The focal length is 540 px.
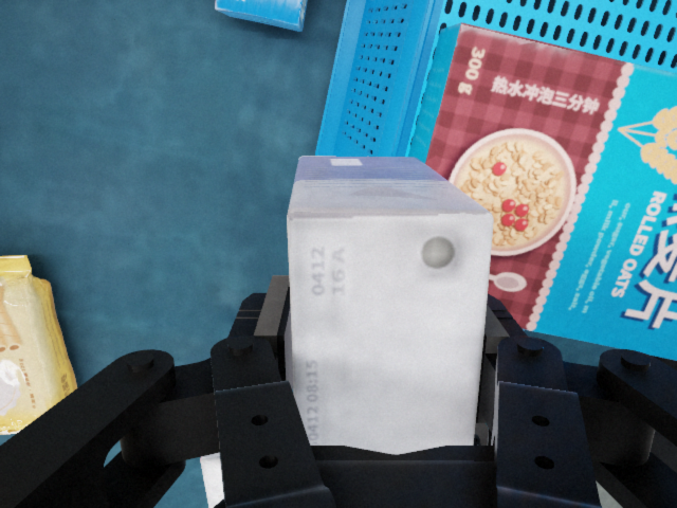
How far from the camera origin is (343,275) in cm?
10.8

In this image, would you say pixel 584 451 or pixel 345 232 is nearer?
pixel 584 451

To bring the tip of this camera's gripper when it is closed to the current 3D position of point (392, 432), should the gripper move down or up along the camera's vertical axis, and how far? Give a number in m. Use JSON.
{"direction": "down", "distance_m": 0.022}

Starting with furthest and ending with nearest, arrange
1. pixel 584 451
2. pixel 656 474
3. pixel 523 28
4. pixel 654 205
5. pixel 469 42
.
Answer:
1. pixel 523 28
2. pixel 654 205
3. pixel 469 42
4. pixel 656 474
5. pixel 584 451

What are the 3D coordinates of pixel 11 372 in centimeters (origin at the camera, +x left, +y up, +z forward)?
(25.1, -9.0, 41.8)

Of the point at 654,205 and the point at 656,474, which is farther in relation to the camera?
the point at 654,205

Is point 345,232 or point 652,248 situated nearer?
point 345,232

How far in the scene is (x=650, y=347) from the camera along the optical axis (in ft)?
0.950

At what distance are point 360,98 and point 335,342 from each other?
28.0cm

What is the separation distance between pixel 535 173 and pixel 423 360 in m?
0.173

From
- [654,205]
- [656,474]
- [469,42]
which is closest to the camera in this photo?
[656,474]

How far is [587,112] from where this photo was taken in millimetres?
248

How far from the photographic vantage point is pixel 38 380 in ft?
1.383

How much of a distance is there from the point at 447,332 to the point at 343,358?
2.2cm

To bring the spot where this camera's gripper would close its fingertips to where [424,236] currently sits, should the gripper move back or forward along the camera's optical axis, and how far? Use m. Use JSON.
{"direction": "back", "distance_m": 0.044}

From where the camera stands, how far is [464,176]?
0.258 metres

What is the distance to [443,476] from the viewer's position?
0.077m

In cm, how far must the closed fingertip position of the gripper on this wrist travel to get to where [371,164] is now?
4.7

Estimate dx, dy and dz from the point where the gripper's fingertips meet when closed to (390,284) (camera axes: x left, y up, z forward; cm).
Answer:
(-0.2, 1.1, -4.1)

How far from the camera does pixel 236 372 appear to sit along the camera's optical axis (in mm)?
101

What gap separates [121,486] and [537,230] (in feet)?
0.732

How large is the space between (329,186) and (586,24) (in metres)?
0.235

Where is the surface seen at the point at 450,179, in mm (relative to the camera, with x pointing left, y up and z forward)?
(-53, 35, 258)

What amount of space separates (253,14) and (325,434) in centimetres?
29.0

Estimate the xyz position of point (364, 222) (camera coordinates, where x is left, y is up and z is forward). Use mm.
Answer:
(-5, 6, 105)

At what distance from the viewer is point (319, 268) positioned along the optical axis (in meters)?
0.107

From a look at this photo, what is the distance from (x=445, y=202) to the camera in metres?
0.112
